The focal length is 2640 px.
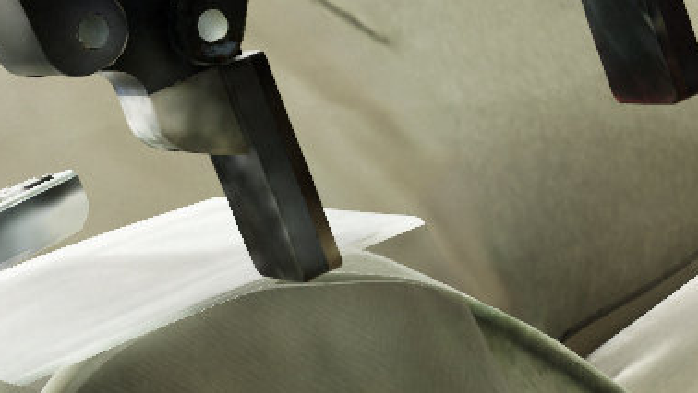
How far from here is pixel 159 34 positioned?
1.346 ft

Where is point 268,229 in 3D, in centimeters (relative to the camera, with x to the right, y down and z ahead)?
(-1.3, 0.5, 42.4)

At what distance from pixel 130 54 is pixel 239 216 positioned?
0.039 meters

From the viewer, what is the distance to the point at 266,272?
1.423 ft

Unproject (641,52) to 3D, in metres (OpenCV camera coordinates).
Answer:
(0.050, -0.025, 0.450)

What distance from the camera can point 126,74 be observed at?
41.0cm

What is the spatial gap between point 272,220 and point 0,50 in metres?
0.051

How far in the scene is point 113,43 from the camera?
1.316 ft

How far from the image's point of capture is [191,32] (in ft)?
1.333

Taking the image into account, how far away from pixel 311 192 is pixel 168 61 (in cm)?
3.1

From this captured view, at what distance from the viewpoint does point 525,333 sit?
832mm

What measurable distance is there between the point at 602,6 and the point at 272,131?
0.072m

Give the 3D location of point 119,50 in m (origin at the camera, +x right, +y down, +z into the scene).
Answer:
(-0.035, -0.022, 0.402)

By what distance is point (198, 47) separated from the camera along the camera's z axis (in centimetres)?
40.7

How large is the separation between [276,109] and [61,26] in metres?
0.038

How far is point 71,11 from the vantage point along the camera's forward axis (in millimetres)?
398

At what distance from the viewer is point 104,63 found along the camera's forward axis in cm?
40.1
